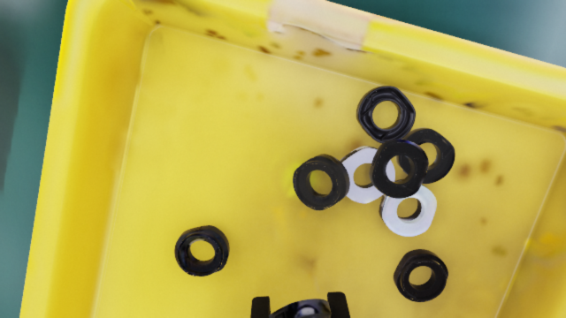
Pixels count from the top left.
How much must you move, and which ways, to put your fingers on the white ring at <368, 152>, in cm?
right: 3.3, then up: 6.8, then forward: 2.9
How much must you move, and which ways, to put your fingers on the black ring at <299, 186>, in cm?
right: 0.1, then up: 5.0, then forward: 3.0
